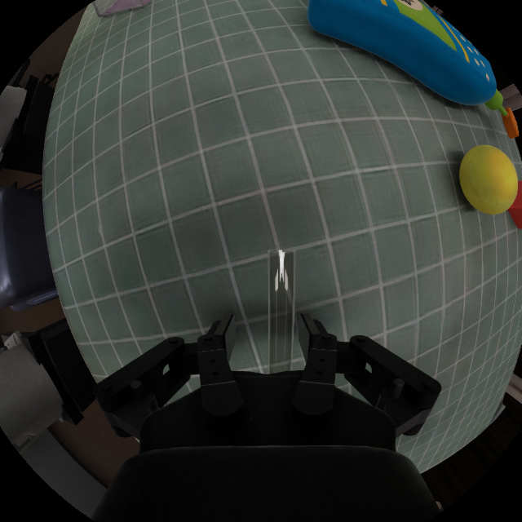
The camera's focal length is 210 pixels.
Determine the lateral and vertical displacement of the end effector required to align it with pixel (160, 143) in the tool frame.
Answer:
Left 9.1 cm / up 14.8 cm.
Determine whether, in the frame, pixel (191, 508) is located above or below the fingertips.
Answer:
Below.
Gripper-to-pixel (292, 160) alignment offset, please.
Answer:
Right 1.9 cm / up 12.4 cm.
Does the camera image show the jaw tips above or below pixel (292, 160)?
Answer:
Below.
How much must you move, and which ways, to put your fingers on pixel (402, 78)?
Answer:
Right 14.3 cm / up 23.9 cm / forward 1.2 cm.
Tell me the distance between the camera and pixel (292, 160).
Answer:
14.7 cm.
